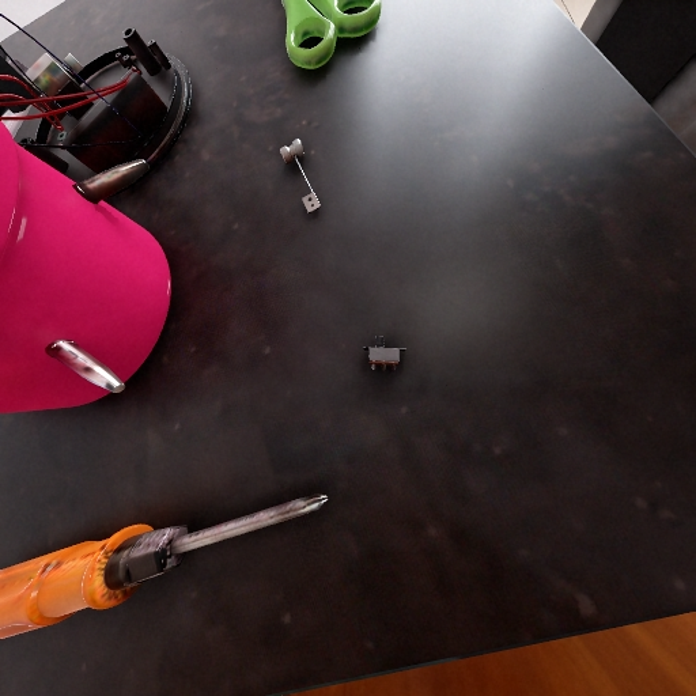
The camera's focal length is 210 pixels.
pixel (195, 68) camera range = 14 centimeters
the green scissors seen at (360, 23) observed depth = 11 centimeters
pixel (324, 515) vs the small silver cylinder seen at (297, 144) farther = The small silver cylinder seen at (297, 144)
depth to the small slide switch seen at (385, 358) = 8 centimeters
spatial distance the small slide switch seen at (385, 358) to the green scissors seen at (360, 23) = 18 centimeters
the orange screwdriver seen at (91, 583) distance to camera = 7 centimeters
